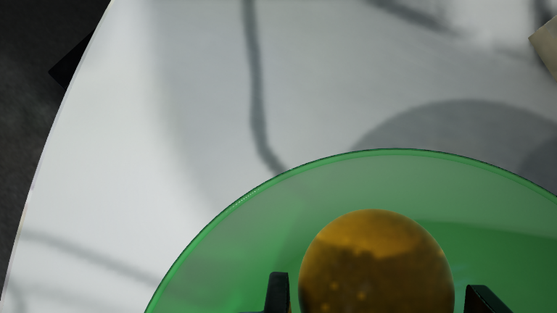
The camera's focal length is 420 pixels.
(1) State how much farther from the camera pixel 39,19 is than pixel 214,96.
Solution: 0.829 m
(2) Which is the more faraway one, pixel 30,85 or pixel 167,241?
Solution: pixel 30,85
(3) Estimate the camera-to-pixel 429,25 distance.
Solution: 0.216 m
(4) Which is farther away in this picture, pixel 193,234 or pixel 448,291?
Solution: pixel 193,234
